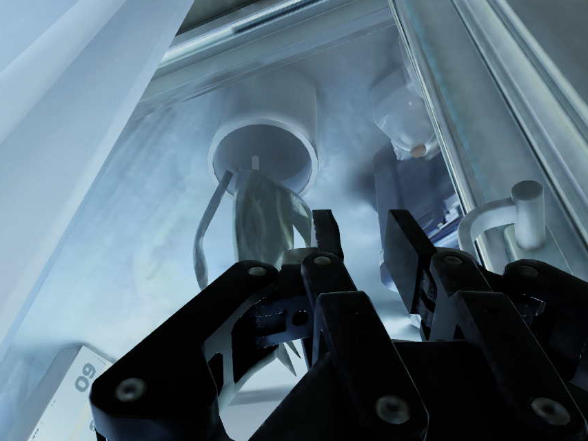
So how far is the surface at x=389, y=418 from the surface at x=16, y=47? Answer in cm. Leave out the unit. 58.7
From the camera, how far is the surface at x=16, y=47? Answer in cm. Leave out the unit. 50.5
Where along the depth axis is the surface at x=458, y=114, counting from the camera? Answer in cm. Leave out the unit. 52.2
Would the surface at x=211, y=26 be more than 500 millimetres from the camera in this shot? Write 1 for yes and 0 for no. 1
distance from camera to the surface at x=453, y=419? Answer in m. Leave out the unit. 0.083
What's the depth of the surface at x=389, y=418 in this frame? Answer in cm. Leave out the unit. 7.4
